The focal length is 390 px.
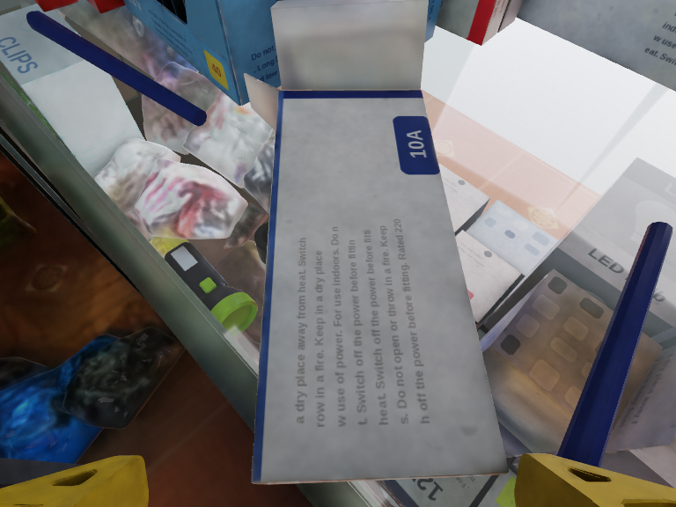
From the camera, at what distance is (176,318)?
137 millimetres

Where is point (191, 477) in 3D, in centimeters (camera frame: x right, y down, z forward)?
(-30.9, 47.2, 81.3)

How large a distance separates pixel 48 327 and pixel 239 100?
1.074 meters

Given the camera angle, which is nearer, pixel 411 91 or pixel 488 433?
pixel 488 433

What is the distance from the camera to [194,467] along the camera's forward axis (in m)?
0.822

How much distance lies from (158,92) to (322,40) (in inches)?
3.39

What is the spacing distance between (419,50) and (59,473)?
0.164 meters

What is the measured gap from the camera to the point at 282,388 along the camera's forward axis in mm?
95

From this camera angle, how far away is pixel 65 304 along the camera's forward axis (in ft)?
3.303

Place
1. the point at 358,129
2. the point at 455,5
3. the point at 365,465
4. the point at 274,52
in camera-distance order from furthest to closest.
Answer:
the point at 455,5 → the point at 274,52 → the point at 358,129 → the point at 365,465

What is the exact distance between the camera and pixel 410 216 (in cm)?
12.2

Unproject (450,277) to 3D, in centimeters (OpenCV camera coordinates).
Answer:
(3.2, 0.7, 11.2)

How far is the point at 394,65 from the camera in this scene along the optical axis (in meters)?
0.151

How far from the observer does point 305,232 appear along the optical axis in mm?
118

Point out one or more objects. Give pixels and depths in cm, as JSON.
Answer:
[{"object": "dark blue rod", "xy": [614, 346], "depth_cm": 12.2}, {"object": "narrow white open box", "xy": [378, 328], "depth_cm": 10.3}]

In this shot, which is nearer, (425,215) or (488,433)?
(488,433)

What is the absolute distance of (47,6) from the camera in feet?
0.747

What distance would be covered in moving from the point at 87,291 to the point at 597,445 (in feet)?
3.877
